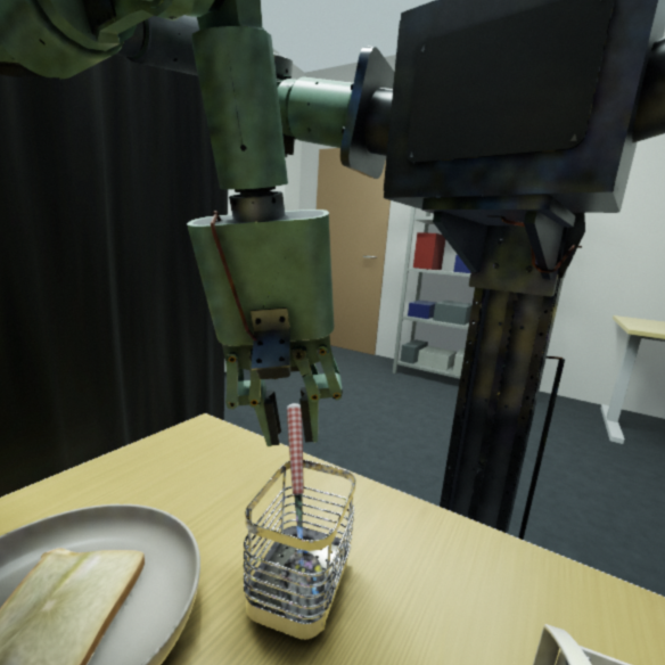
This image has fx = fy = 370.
what depth is point [154, 437] at -> around 59.6 cm
Give the depth of the wire cutlery basket at pixel [256, 594] relative to the camera. -> around 32.2 cm
How far off is the spoon at pixel [296, 428] from whoever took this picture? -> around 37.5 cm
Which object, the bread slice at pixel [57, 621] or point [196, 449], has more distance to the camera? -> point [196, 449]
Find the real distance, not the image one, between point [196, 449] and point [465, 224]. -> around 54.1 cm
how far away is point [546, 485] from the camera in this shot -> around 177.9 cm
Which object lies further away from the lens, point [597, 498] or point [254, 99]? -> point [597, 498]
